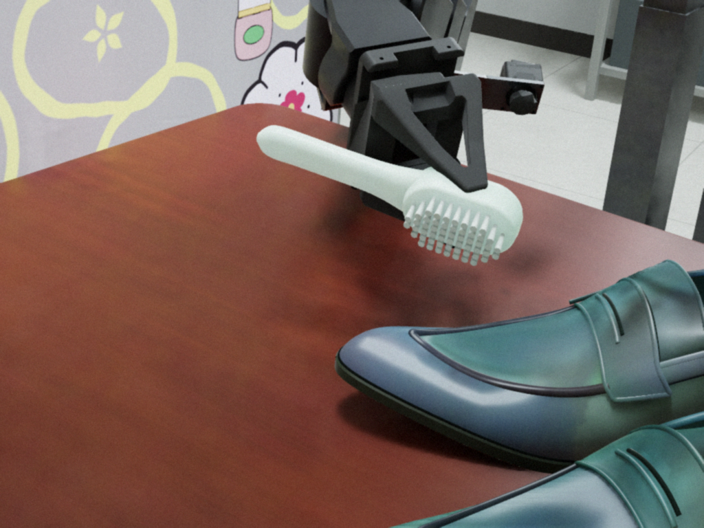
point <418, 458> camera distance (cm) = 61.8
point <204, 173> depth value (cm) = 95.1
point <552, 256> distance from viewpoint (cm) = 85.3
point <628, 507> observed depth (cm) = 48.4
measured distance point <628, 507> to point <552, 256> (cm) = 38.6
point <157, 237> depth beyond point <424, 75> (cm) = 16.3
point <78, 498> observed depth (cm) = 56.9
